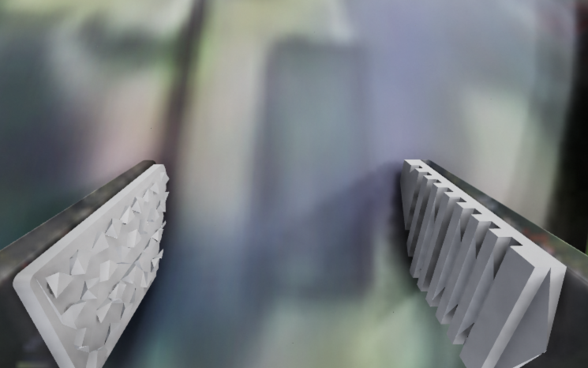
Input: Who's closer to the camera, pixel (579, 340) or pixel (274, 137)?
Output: pixel (579, 340)
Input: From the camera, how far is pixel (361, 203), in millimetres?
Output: about 67 millimeters
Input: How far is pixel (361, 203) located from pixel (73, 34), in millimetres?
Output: about 97 millimeters
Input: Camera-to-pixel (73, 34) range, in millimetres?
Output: about 77 millimeters
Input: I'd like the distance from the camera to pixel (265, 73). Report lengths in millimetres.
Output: about 75 millimeters
